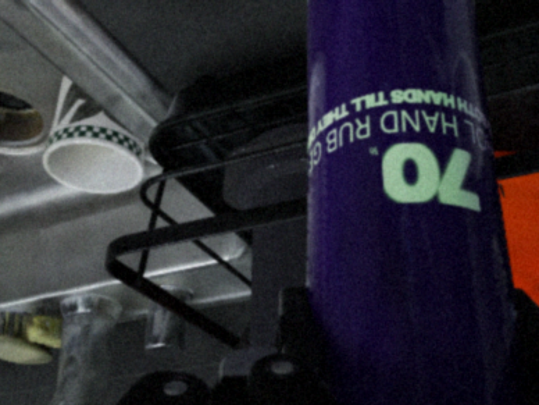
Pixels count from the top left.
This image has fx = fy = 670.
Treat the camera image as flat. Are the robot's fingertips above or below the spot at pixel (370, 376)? above
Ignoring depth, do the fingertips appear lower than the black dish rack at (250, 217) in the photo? yes
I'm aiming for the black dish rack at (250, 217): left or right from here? left
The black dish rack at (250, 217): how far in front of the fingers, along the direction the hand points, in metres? ~0.130 m
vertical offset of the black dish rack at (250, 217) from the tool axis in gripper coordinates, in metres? down: 0.016 m
